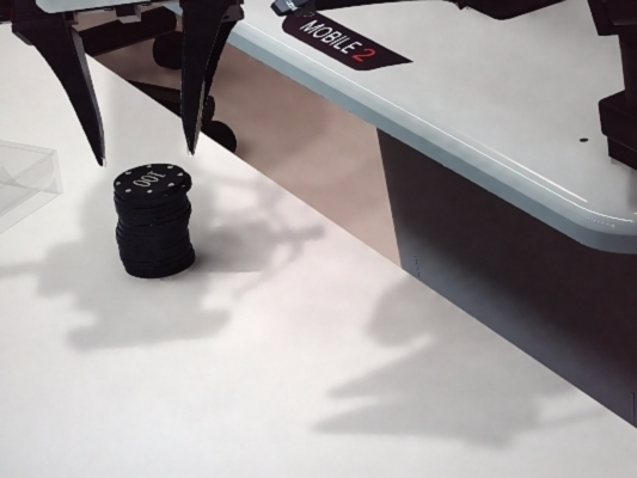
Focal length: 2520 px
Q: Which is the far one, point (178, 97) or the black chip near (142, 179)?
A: Point (178, 97)
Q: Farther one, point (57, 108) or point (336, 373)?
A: Point (57, 108)
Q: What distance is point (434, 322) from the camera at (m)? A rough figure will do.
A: About 1.3 m
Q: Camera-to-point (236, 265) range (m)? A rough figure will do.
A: About 1.3 m
